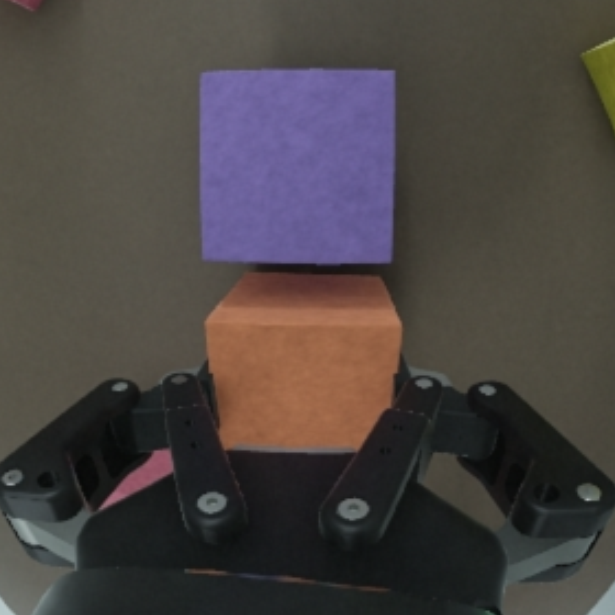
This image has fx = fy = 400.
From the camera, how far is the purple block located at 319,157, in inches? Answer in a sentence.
In this image, the depth of the purple block located at 319,157 is roughly 4.8 in.

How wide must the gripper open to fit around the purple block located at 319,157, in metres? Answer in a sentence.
Width-wise, the purple block located at 319,157 comes in at 0.062 m.

